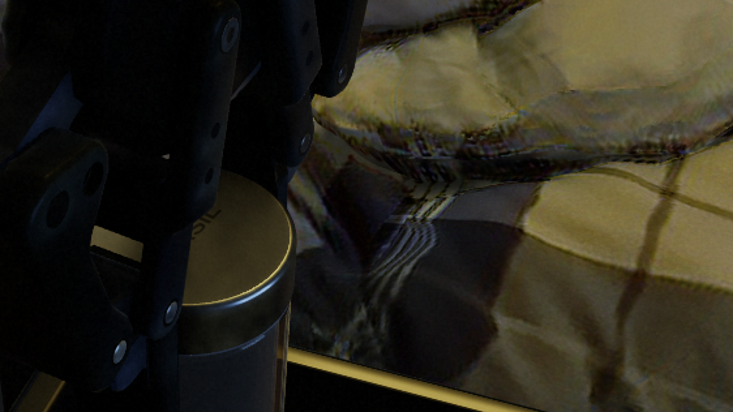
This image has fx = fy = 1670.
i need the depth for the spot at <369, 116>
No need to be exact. 109 cm
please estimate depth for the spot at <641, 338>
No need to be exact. 100 cm
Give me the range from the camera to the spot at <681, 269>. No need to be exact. 103 cm
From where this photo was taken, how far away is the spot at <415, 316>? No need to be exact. 99 cm
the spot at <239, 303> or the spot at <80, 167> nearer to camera the spot at <80, 167>
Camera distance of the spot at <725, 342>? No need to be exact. 100 cm
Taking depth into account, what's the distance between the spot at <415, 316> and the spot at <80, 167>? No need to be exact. 74 cm
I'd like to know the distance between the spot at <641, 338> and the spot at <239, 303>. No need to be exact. 70 cm
